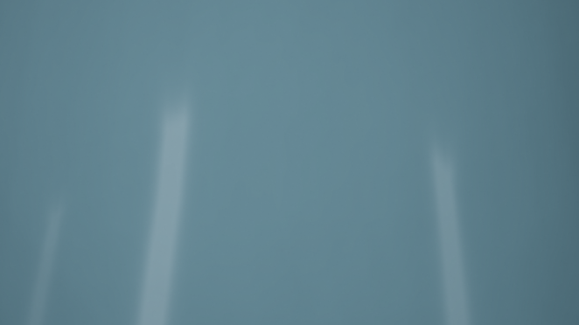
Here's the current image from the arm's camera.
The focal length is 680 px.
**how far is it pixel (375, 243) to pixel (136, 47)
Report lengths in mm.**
16

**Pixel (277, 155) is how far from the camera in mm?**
32

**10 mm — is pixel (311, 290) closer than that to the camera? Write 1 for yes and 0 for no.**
0

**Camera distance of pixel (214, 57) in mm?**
34

